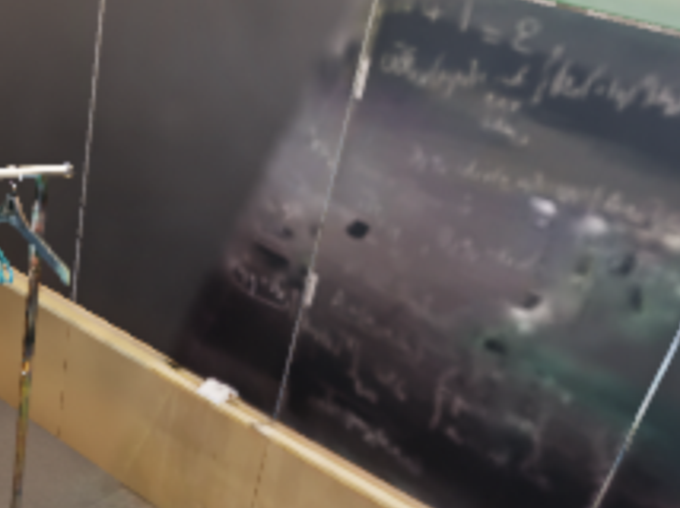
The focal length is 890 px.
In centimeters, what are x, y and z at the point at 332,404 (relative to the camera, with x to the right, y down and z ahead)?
(-2.6, 50.2, 297.8)

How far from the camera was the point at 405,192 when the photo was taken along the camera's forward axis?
268.6 cm

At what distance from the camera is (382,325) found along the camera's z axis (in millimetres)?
2814

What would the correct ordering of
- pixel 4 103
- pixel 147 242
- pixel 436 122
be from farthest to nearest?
pixel 4 103 > pixel 147 242 > pixel 436 122

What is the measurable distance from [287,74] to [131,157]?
73.6 cm

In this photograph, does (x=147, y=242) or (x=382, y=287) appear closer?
(x=382, y=287)

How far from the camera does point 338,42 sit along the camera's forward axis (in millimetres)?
2702

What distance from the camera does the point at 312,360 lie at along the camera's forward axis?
9.781ft

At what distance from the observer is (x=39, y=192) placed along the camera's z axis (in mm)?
2260

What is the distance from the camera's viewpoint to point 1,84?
11.488 ft

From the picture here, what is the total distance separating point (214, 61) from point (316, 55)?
38.5 centimetres

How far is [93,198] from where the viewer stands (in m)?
3.365

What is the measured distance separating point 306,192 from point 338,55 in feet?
1.372

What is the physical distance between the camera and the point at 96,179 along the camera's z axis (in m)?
3.334

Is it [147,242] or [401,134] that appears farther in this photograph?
[147,242]

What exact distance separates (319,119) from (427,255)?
52.8cm

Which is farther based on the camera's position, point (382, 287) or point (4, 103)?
point (4, 103)

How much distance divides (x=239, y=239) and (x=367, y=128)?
61.1 cm

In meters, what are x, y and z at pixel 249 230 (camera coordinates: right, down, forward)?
(-0.304, -0.080, 3.008)

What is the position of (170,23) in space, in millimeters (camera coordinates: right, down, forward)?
(-564, -755, 3004)

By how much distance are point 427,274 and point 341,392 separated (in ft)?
1.710

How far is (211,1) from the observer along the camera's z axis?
2.902m

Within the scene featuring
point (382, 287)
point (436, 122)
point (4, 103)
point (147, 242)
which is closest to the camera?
point (436, 122)
